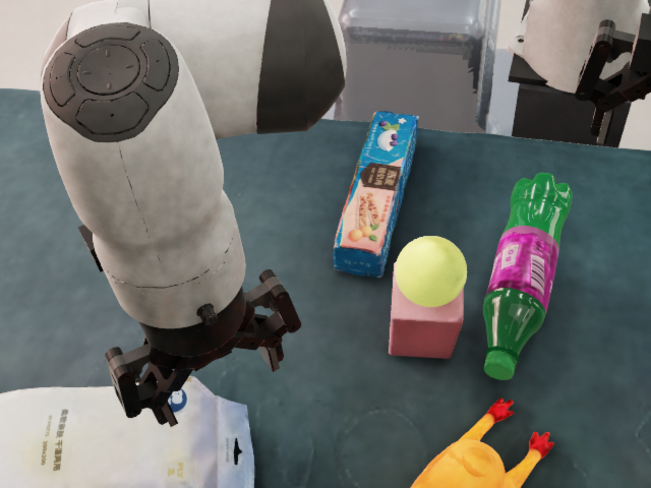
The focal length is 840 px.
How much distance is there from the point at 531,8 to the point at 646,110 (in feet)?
3.771

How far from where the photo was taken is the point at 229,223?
510 mm

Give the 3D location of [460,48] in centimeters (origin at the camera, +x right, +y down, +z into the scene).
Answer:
(18.3, -26.7, 114.9)

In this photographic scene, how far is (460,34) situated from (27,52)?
1.642 meters

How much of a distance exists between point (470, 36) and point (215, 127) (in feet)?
2.306

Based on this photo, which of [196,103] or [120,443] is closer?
[196,103]

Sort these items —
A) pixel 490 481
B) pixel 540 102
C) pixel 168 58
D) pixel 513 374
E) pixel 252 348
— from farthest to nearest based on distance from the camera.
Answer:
pixel 540 102 → pixel 513 374 → pixel 490 481 → pixel 252 348 → pixel 168 58

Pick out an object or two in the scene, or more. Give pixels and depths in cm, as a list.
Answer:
- yellow ball (424, 271): 76.4 cm
- green plastic bottle (515, 256): 85.0 cm
- yellow rubber chicken (475, 461): 69.9 cm

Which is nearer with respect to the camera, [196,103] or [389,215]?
[196,103]

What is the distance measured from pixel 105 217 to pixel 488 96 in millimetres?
938

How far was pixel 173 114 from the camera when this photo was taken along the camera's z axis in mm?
419

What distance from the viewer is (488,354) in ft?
2.662

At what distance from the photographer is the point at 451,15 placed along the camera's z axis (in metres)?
1.142

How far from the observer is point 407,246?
2.588 feet

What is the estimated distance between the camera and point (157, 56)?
423mm

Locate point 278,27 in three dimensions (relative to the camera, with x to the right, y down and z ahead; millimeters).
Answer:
(-28, -126, 490)

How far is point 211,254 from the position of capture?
1.630ft

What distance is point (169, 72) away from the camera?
0.424 metres
